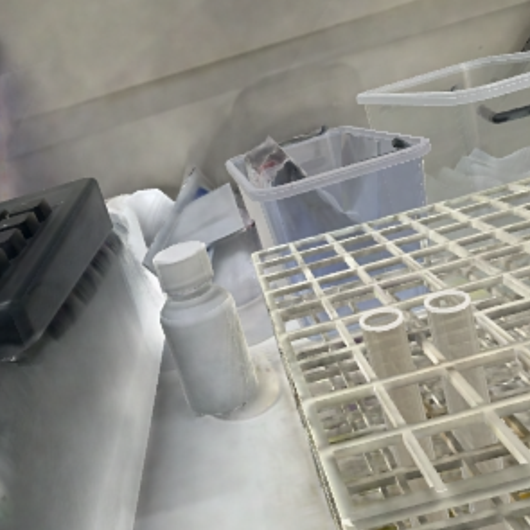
Input: What size is the white bottle @ 187,320 along its longest edge?
A: 4.3cm
B: 6.4cm
Output: B
Input: Could you tell me whether the white bottle @ 187,320 would fit into a gap 8cm wide?
A: Yes
B: No
Output: A
